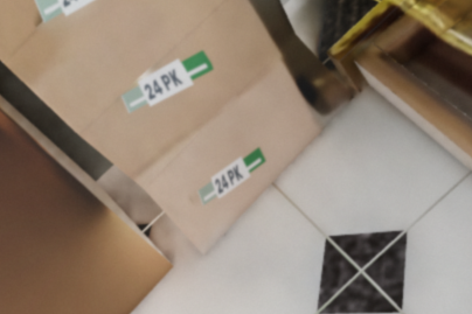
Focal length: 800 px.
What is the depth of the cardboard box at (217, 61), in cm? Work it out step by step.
Real span ≈ 33.5 cm
Edge pixels: (109, 160), (281, 4)
Span in the image = sqrt((281 - 109)^2 + (160 - 4)^2) = 232 px
Depth = focal length * real span / span in the image = 800 * 33.5 / 232 = 115.5 cm
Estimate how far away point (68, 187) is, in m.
1.11
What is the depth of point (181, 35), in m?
1.09
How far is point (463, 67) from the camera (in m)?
1.16
